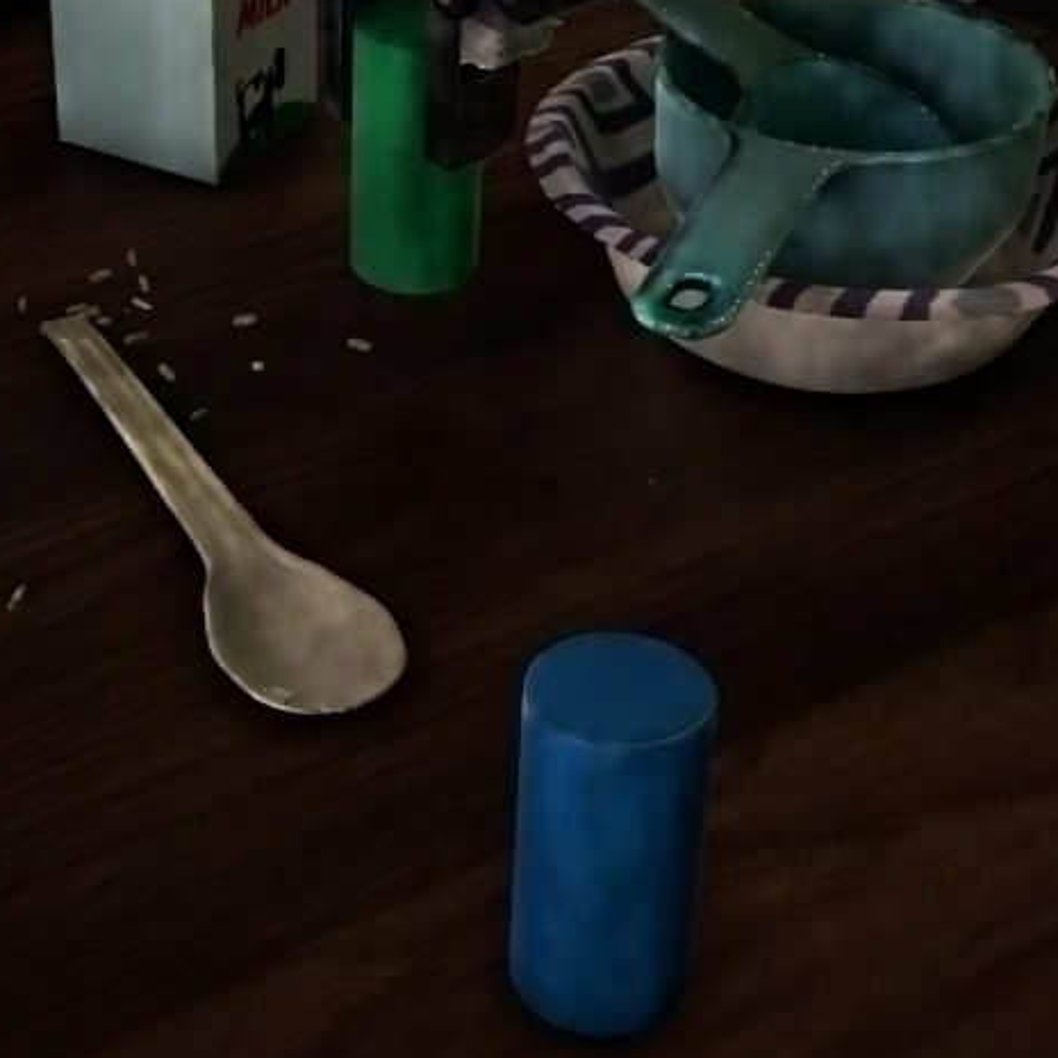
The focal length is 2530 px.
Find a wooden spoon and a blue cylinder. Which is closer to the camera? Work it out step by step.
Wooden spoon: pixel (310, 651), depth ≈ 48.8 cm
Blue cylinder: pixel (638, 756), depth ≈ 37.6 cm
Compare the depths: 37.6 < 48.8
Closer: blue cylinder
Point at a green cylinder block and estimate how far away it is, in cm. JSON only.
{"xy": [390, 249], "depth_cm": 55.8}
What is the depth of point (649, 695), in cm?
38.6
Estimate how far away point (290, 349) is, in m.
0.588
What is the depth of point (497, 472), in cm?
54.5
